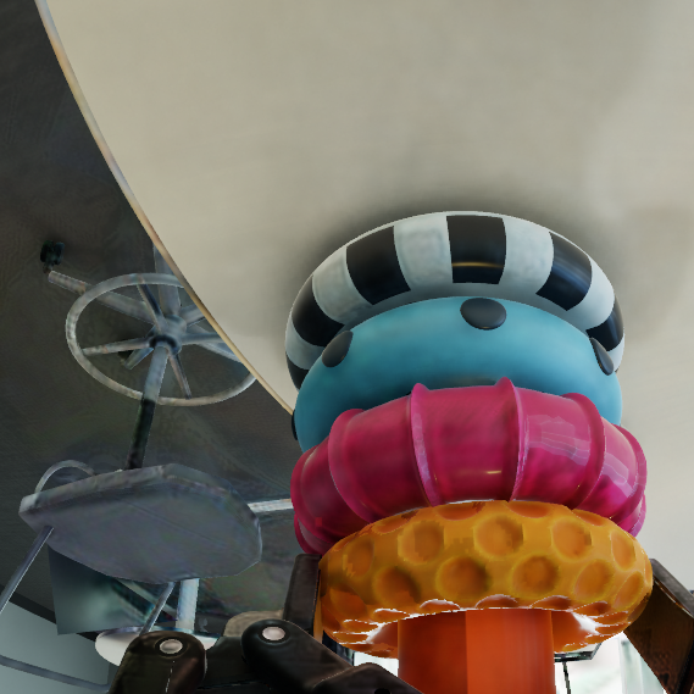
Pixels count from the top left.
Checking the high chair near [99, 522] against point [588, 604], the one with less depth is point [588, 604].
The orange ring near [450, 564] lies at roughly 11.1 cm from the camera.
distance from point [690, 412] to the high chair near [99, 522] is roughly 115.6 cm
As the crow flies, point [550, 410] to the orange ring near [450, 564] is 3.9 cm.
